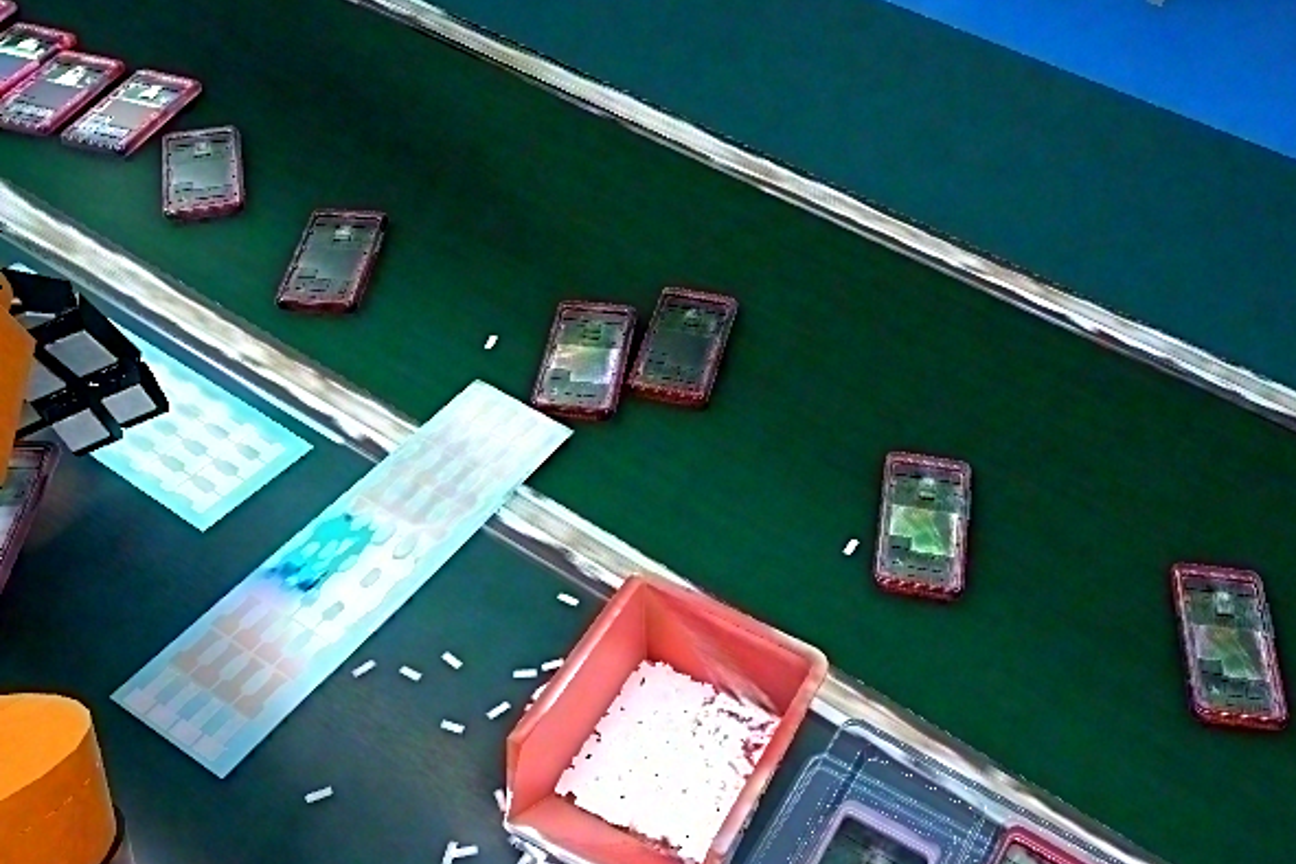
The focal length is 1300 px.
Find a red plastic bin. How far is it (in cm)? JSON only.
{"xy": [604, 851], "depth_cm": 72.4}
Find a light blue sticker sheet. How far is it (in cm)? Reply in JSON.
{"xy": [283, 597], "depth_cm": 84.4}
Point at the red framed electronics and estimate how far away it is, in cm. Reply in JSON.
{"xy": [1202, 599], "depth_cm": 91.1}
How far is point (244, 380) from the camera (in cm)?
98.0
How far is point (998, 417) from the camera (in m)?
1.034
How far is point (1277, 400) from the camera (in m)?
1.072
